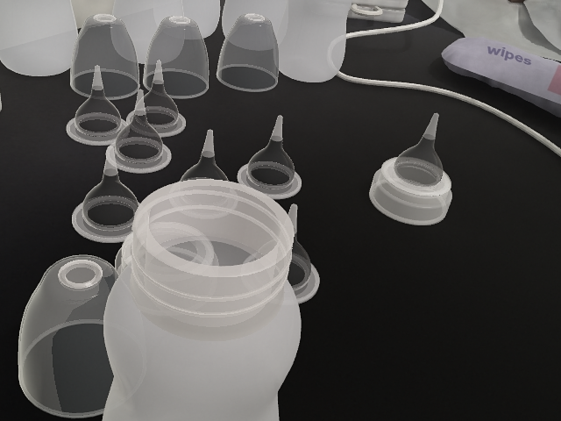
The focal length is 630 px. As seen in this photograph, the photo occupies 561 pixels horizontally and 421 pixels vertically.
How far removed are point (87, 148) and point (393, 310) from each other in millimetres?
190

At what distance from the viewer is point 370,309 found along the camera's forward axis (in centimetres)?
27.7

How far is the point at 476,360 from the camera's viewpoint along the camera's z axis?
0.860 ft

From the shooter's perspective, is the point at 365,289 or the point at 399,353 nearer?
the point at 399,353

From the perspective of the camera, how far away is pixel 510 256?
0.326 m

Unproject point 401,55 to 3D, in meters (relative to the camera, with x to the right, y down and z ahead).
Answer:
(0.105, -0.134, 0.546)

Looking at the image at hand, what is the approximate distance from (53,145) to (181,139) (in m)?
0.073

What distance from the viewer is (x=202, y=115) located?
0.401m

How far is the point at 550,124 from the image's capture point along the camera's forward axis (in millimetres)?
473

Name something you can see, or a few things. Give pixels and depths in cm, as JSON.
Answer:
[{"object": "white baby bottle", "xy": [202, 344], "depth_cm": 13.8}, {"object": "baby bottle teat", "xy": [104, 116], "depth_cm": 35.2}, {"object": "clear dome cap", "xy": [248, 56], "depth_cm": 42.8}]

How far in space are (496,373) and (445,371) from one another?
22mm

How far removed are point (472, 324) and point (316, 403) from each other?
8.9 centimetres

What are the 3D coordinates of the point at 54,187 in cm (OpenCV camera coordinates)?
(-11.4, -1.2, 31.4)

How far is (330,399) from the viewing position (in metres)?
0.234

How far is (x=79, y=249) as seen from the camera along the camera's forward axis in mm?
279

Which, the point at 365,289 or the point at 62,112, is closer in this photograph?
the point at 365,289

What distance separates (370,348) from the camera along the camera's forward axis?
258mm

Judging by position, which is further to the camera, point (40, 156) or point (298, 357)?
point (40, 156)
